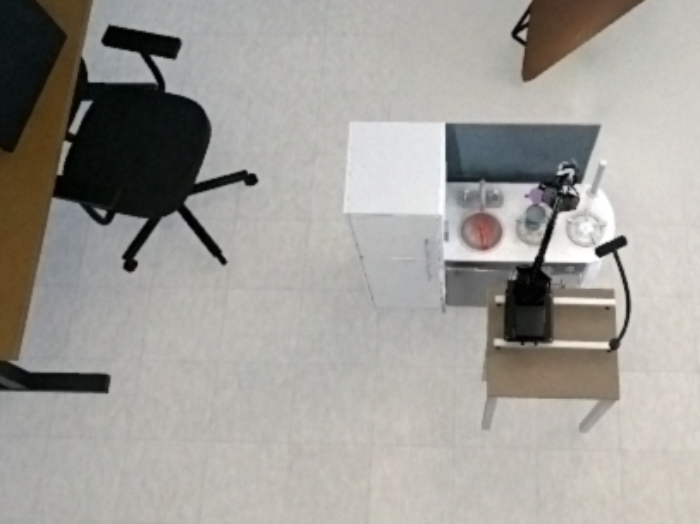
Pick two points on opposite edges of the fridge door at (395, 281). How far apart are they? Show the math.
Real size ≈ 25.8 cm
Edges: (368, 281), (439, 281)
Apparent size = 439 − 368 = 71 px
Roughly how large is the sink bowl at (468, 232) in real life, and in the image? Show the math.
Real size ≈ 15.6 cm
Edges: (464, 215), (496, 247)
Apparent size = √((496 − 464)² + (247 − 215)²) = 45 px
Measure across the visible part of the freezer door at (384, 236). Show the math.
Real size ≈ 26.0 cm
Edges: (354, 235), (438, 239)
Apparent size = √((438 − 354)² + (239 − 235)²) = 84 px
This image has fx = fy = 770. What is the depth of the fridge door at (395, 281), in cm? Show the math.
Distance from the camera = focal length × real size ÷ apparent size = 770 × 25.8 ÷ 71 = 279.8 cm
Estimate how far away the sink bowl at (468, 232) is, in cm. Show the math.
Distance from the camera = focal length × real size ÷ apparent size = 770 × 15.6 ÷ 45 = 266.9 cm
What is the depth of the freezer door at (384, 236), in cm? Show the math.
Distance from the camera = focal length × real size ÷ apparent size = 770 × 26.0 ÷ 84 = 238.3 cm
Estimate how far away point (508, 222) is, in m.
2.610
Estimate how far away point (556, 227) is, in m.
2.598
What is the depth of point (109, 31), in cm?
265.5
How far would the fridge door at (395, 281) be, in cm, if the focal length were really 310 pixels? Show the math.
Distance from the camera = focal length × real size ÷ apparent size = 310 × 25.8 ÷ 71 = 112.6 cm
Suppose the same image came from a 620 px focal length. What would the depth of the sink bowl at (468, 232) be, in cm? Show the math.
Distance from the camera = focal length × real size ÷ apparent size = 620 × 15.6 ÷ 45 = 214.9 cm
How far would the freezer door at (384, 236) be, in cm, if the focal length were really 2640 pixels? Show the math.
Distance from the camera = focal length × real size ÷ apparent size = 2640 × 26.0 ÷ 84 = 817.1 cm
